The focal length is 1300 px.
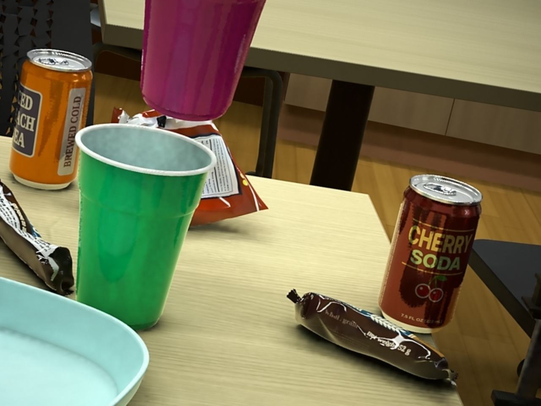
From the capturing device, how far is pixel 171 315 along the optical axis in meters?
0.896

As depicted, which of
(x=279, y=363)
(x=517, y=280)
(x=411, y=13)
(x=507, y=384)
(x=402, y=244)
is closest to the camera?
(x=279, y=363)

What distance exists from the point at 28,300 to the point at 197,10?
0.699 ft

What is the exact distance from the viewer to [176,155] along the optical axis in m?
0.885

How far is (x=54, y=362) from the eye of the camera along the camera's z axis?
0.791m

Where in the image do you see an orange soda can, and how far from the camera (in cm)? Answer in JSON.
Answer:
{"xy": [39, 118], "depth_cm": 104.7}

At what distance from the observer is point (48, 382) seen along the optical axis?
76.5cm

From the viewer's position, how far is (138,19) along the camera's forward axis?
1.745m

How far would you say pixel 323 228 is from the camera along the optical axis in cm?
111.9

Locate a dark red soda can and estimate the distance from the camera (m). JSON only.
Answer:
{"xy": [424, 232], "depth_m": 0.922}

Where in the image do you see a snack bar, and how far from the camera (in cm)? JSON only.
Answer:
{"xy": [352, 334], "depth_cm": 88.1}

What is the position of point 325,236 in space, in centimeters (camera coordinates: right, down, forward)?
(4.6, 2.8, 110.2)

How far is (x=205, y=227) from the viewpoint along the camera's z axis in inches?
41.97

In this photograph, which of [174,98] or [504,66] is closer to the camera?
[174,98]

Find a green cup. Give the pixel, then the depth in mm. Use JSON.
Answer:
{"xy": [151, 165], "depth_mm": 892}

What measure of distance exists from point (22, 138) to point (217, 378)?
1.088 ft

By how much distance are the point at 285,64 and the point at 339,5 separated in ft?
1.399

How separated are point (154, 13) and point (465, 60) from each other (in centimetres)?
119.7

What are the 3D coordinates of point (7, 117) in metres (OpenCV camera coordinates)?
(-0.283, -0.092, 1.400)

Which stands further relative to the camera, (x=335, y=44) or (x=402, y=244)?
(x=335, y=44)

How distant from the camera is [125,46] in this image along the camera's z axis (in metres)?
1.701
